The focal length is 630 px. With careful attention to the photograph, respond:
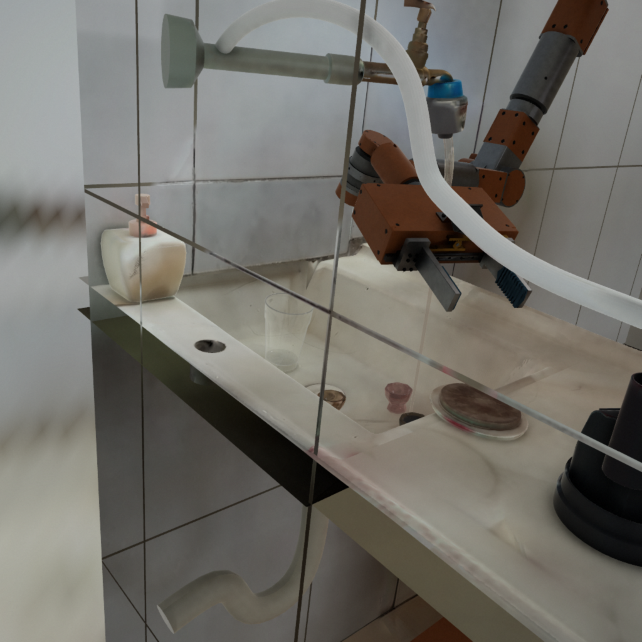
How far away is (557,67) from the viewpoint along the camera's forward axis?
1003 millimetres

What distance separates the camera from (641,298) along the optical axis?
1995 mm

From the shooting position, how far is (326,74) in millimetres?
590

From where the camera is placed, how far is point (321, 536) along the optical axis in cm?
93.8

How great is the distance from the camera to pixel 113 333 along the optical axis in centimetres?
80.1

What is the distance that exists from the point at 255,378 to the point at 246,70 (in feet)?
0.96

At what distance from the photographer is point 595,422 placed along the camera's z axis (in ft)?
1.53

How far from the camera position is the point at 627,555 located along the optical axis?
0.44m

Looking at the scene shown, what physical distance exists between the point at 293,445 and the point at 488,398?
0.662ft

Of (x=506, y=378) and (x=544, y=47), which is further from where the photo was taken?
(x=544, y=47)

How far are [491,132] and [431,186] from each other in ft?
2.33

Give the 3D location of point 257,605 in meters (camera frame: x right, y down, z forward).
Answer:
(-0.091, 0.410, 0.902)

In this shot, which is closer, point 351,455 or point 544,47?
point 351,455

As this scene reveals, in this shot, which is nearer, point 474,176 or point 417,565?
point 417,565

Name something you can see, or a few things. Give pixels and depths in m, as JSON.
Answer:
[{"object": "white hose", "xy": [590, 297], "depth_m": 0.339}, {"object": "small pink glass", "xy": [401, 394], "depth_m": 0.801}]

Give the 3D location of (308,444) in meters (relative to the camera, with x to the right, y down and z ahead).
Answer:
(-0.010, 0.103, 0.518)

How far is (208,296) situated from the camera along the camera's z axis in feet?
3.11

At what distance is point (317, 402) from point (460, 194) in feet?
0.97
